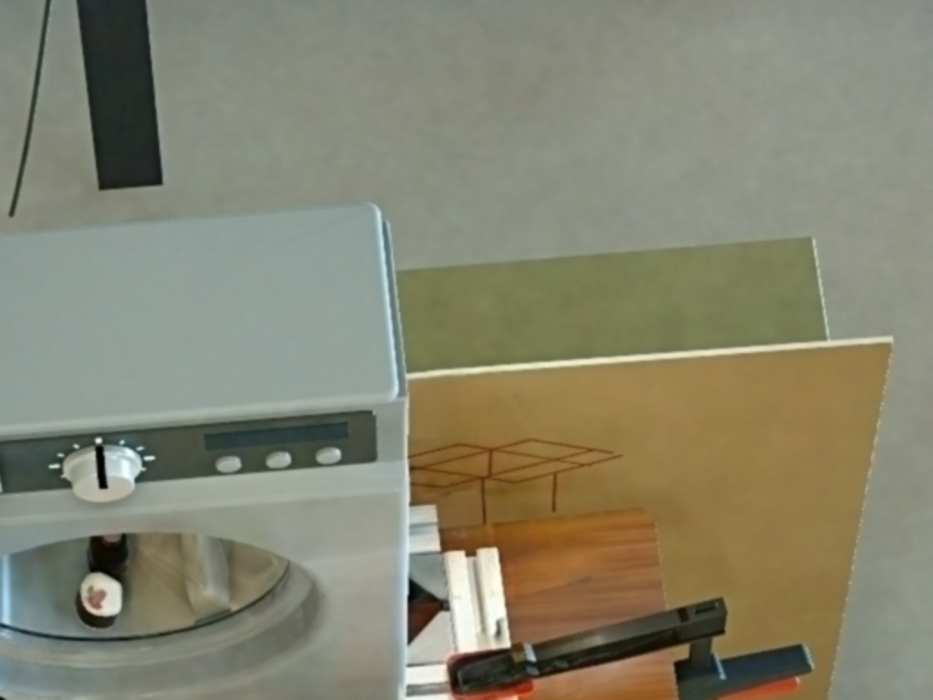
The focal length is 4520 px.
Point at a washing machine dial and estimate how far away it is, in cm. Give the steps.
Location: (108, 462)
Endpoints: (63, 473), (138, 473)
Span in the image = 138 - 63 = 75 px
True span ≈ 4.8 cm
Distance = focal length · true span / span in the image = 4520 · 4.8 / 75 = 289.3 cm
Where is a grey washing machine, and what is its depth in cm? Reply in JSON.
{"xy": [49, 352], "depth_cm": 285.5}
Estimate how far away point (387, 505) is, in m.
2.927
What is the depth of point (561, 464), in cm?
333.3
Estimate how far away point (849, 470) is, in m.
3.373
